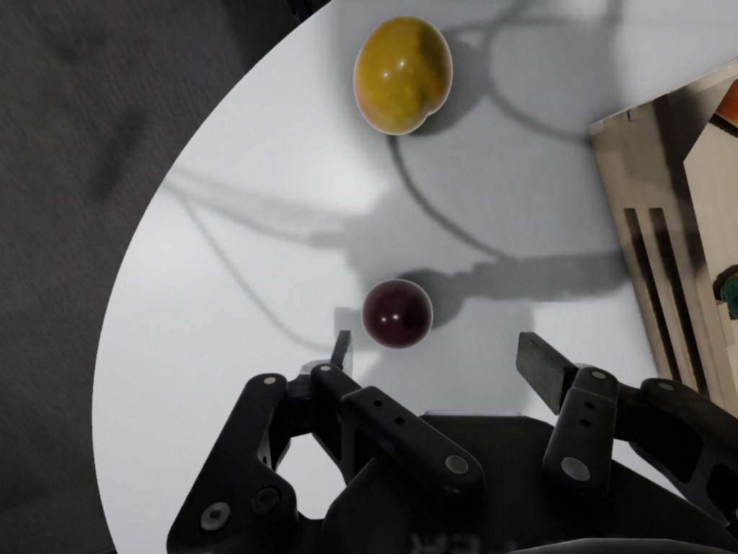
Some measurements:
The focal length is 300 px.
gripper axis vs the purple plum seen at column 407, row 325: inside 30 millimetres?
yes

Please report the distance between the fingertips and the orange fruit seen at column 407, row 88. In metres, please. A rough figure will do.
0.14 metres

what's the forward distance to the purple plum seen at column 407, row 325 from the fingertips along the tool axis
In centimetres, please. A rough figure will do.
3 centimetres

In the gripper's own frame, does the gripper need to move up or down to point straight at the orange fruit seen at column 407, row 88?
up

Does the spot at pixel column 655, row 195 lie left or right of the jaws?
right

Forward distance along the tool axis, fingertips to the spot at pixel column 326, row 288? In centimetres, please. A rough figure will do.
8 centimetres

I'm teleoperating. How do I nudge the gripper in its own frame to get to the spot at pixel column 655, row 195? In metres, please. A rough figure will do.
0.14 metres right / 0.08 metres up / 0.04 metres forward

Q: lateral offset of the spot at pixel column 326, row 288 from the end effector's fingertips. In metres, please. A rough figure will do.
0.07 metres left

